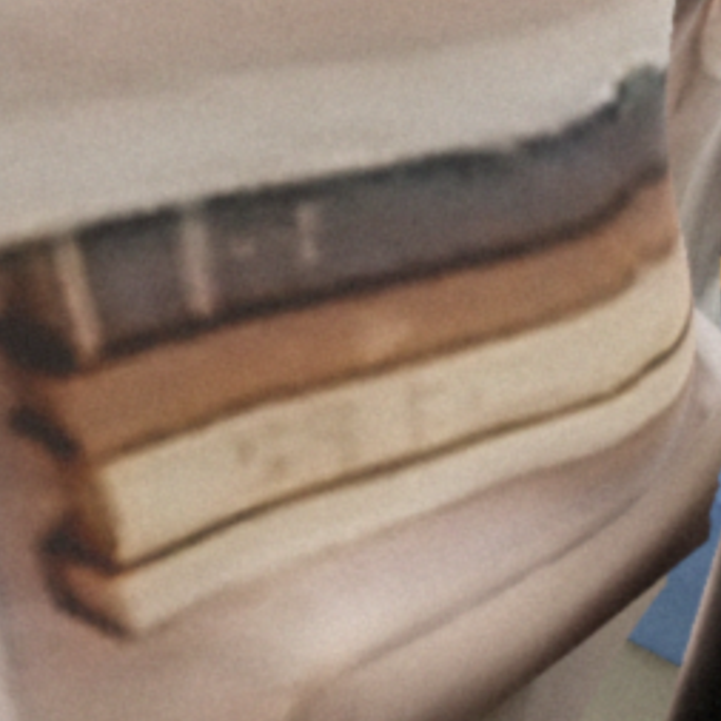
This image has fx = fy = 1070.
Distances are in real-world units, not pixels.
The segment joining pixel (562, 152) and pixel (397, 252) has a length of 36 millimeters.
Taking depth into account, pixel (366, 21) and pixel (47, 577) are 98 millimeters apart.
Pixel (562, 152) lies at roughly 188 millimeters from the camera.
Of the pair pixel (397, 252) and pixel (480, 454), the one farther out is pixel (480, 454).
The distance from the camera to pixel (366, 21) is 159 millimeters.
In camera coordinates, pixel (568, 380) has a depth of 214 millimeters.
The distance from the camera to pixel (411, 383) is 195 millimeters.
